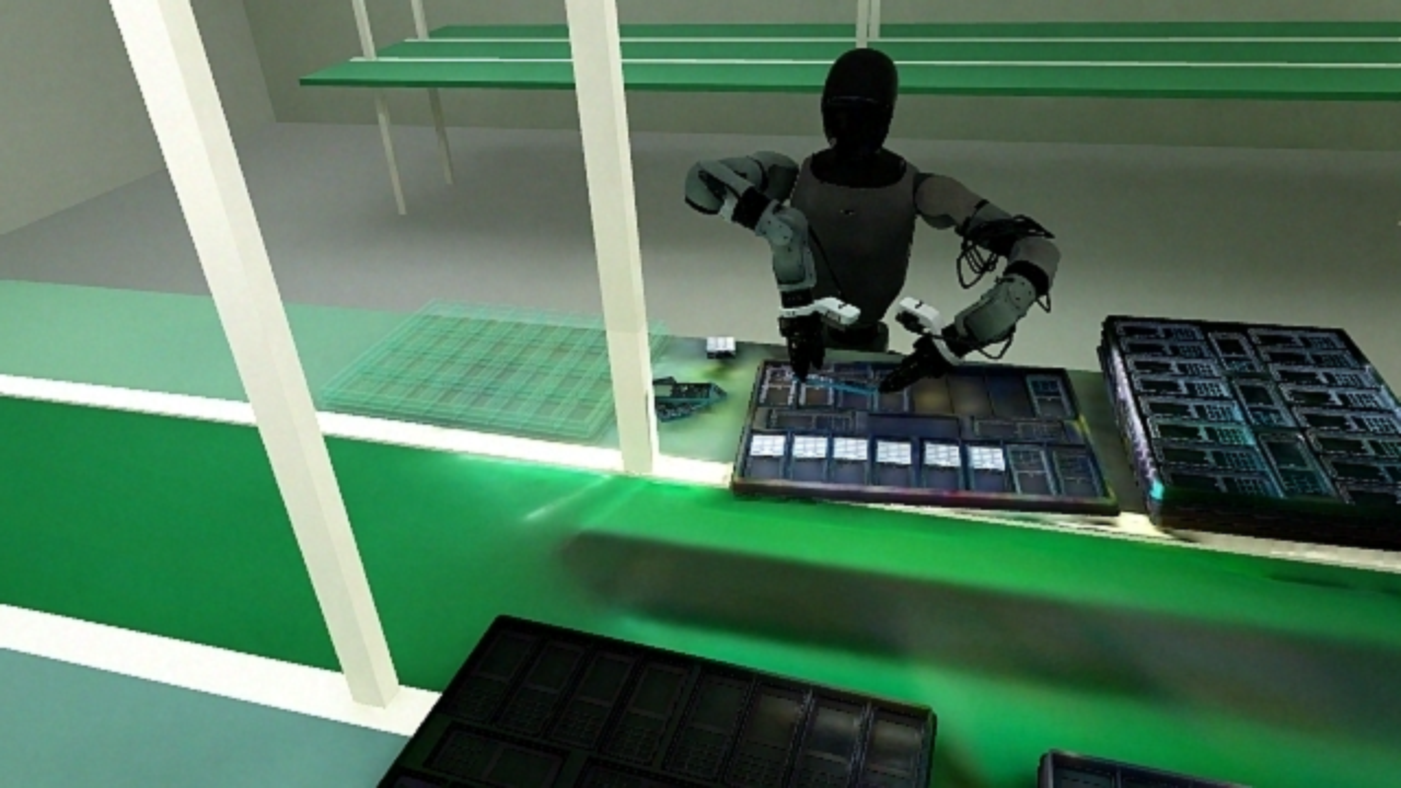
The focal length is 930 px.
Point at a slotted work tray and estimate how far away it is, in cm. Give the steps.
Pixel: (986, 386)
Edges: (744, 424), (1094, 443)
Size in the image = sqrt((1094 - 744)**2 + (443 - 424)**2) = 351 px
Physical size ~ 52.3 cm
Distance = focal length * physical size / size in the image = 930 * 52.3 / 351 = 138.6 cm
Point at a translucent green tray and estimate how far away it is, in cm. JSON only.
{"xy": [596, 395], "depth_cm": 152.4}
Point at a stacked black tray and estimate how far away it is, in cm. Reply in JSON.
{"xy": [1189, 484], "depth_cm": 121.3}
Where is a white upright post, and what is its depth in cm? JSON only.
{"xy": [633, 423], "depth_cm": 133.4}
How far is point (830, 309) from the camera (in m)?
1.373
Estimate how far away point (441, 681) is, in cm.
105.9
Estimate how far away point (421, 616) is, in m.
1.152
